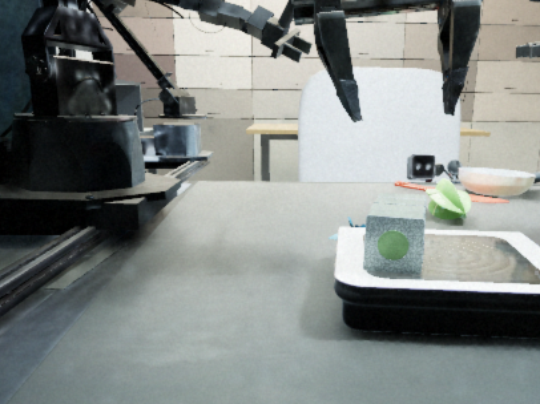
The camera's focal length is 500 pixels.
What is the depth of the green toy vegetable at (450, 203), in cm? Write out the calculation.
Real span ≈ 4.7 cm
Endpoints: (439, 192), (465, 219)
Span in the image = √((465 − 439)² + (219 − 192)²) = 37 px
Depth = focal length × real span ÷ span in the image = 500 × 4.7 ÷ 37 = 63.5 cm
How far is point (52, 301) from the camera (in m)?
0.359
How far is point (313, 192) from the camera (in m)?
0.797
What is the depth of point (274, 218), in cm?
61.4
